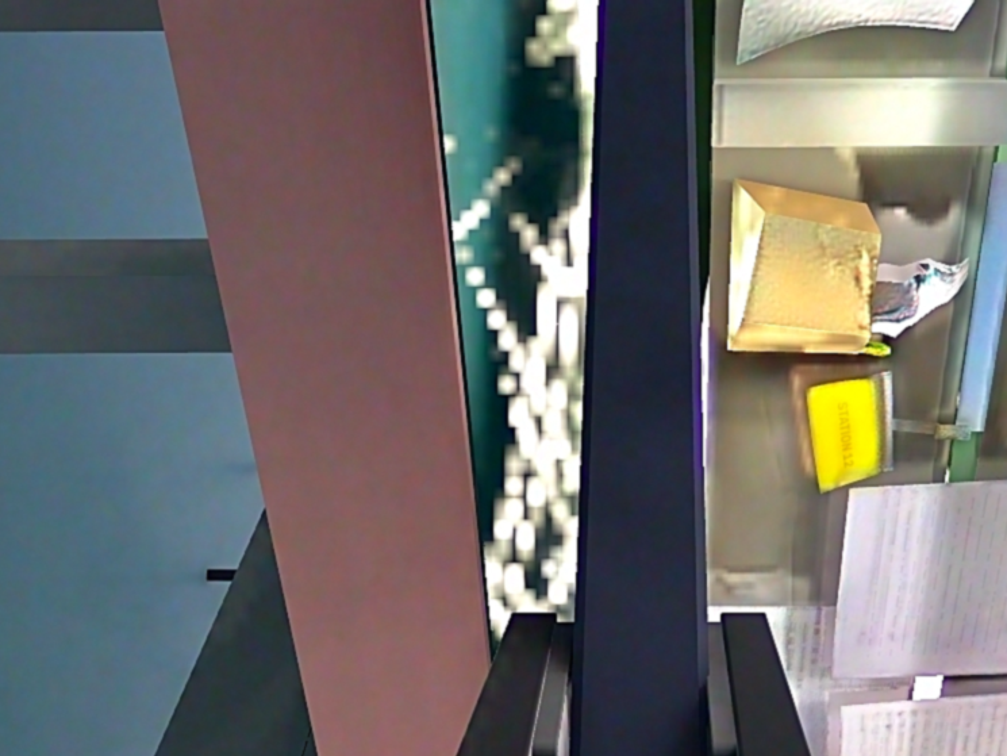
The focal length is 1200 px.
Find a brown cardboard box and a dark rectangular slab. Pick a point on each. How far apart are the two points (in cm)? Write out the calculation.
Brown cardboard box: pixel (821, 281), depth ~ 81.6 cm
Dark rectangular slab: pixel (635, 730), depth ~ 15.1 cm
Offset in the image plane ~ 16.3 cm
Depth offset = 81.6 - 15.1 = 66.5 cm
Straight-line distance = sqrt(offset in the image plane**2 + depth offset**2) = sqrt(16.3**2 + 66.5**2) = 68.5 cm
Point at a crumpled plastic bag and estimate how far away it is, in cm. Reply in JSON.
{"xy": [896, 313], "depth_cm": 84.4}
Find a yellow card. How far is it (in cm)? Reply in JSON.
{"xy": [861, 429], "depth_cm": 93.3}
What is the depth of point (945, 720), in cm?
109.0
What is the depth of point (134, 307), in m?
0.550
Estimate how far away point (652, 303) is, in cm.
18.7
